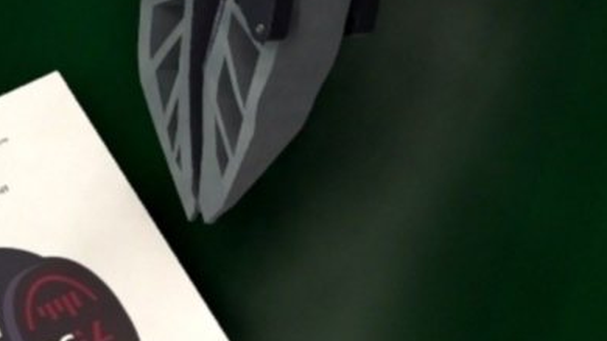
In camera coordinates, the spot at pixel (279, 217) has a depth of 39.6 inches.
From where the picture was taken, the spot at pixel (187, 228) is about 39.5 inches away.
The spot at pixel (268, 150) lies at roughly 36.9 inches from the camera.
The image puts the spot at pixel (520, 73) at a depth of 40.6 inches.
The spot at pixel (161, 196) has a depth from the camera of 39.7 inches.
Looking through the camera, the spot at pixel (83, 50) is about 40.8 inches away.
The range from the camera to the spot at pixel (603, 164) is 39.9 inches.
